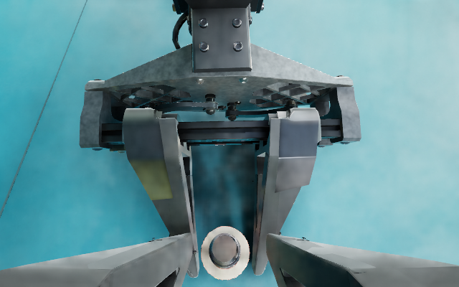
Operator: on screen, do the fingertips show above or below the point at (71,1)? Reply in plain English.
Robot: The fingertips appear below the point at (71,1) in the image.
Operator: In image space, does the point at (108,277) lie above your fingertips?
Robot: No.
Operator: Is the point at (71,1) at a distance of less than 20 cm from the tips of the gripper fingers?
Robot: No.
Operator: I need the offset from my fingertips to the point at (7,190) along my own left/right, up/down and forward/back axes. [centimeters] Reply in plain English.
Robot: Getting the fingertips onto the point at (7,190) requires moving 16.3 cm to the left, 0.9 cm up and 5.4 cm forward.
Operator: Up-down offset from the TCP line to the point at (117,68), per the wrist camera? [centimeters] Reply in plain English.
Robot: The gripper's vertical error to the point at (117,68), expressed in its own frame, is 10.9 cm up.
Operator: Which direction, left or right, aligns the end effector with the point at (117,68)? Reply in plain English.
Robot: In the photo, the point at (117,68) is found to the left of the gripper.
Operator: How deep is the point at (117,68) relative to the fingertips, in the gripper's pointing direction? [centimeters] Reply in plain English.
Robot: Moving straight along its axis, the tool tip reaches the level of the point at (117,68) after 12.2 cm.
